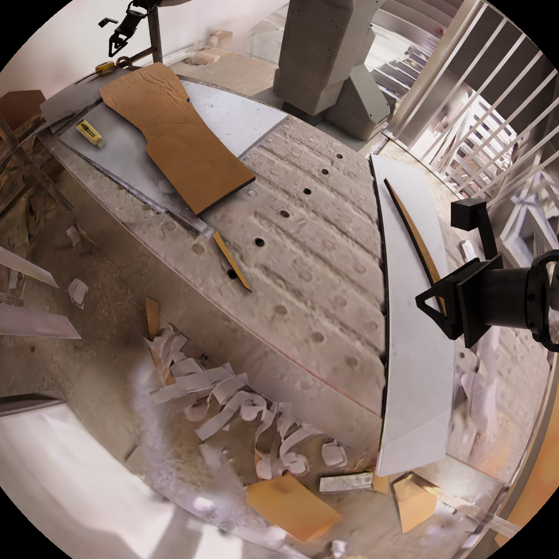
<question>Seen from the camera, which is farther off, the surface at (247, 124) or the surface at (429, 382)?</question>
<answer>The surface at (247, 124)</answer>
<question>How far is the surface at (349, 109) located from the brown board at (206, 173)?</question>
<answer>Roughly 27.2 in</answer>
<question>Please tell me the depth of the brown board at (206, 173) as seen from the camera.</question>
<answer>Roughly 12.7 in</answer>
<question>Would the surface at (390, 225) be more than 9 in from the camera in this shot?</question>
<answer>Yes</answer>
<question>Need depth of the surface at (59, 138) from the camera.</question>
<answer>Roughly 13.5 in</answer>
